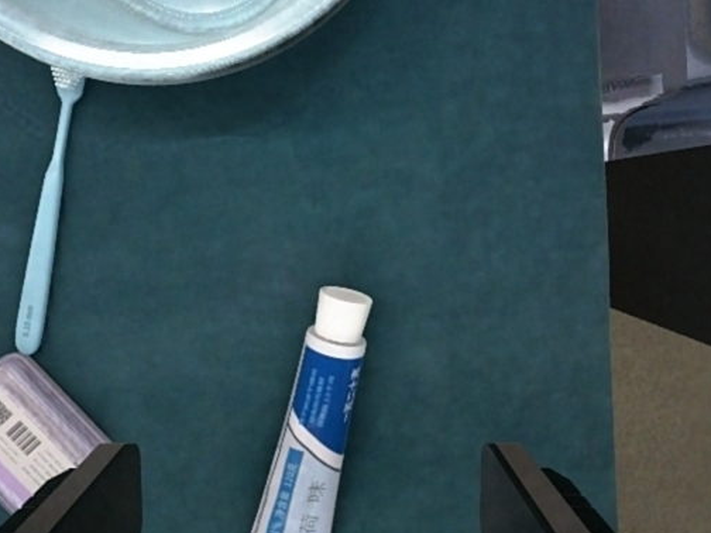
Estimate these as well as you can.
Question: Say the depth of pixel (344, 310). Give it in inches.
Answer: Approximately 13.2 in.

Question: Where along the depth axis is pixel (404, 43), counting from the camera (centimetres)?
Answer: Approximately 36.1 cm.

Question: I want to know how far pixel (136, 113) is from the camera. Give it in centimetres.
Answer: Approximately 36.1 cm.

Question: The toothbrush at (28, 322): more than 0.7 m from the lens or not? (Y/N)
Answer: N.

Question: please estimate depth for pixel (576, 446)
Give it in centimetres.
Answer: Approximately 39.0 cm.

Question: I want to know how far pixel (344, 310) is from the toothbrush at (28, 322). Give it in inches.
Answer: Approximately 7.7 in.

